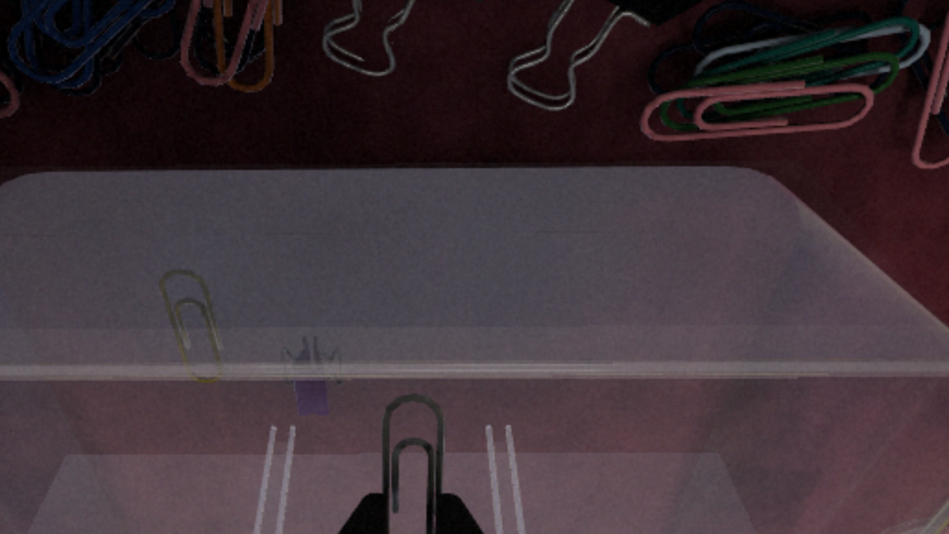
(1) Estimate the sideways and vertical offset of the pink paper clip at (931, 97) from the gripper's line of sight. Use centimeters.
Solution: right 7.1 centimeters, up 5.6 centimeters
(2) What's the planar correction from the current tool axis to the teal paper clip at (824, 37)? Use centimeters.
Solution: right 5.1 centimeters, up 6.5 centimeters
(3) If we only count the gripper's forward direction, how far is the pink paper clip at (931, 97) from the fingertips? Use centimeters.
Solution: around 2.5 centimeters
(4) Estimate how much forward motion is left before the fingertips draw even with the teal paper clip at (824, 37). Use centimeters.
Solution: around 1.7 centimeters
